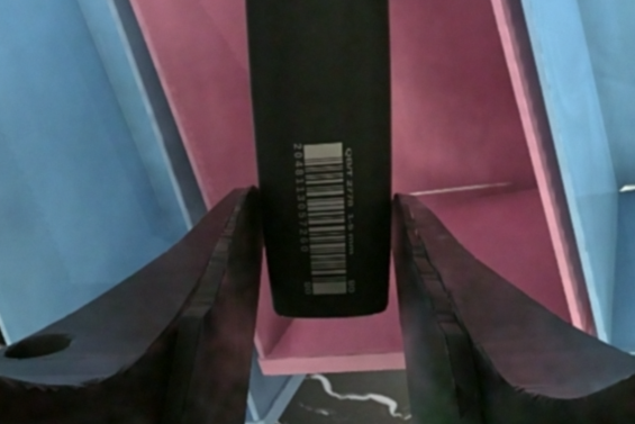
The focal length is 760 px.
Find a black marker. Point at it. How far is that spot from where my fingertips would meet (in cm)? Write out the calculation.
Where the fingertips would meet: pixel (325, 185), depth ~ 14.4 cm
Black marker: pixel (324, 56), depth ~ 14.0 cm
Ahead = object depth - fingertip depth = 14.0 - 14.4 = -0.4 cm
Right of the fingertips ~ 0.0 cm
Down from the fingertips ~ -2.4 cm
Straight-line distance = sqrt(ahead**2 + right**2 + down**2) = sqrt((-0.4)**2 + 0.0**2 + (-2.4)**2) = 2.4 cm
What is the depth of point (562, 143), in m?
0.136
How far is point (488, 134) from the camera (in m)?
0.215
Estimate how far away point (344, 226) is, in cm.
14.2
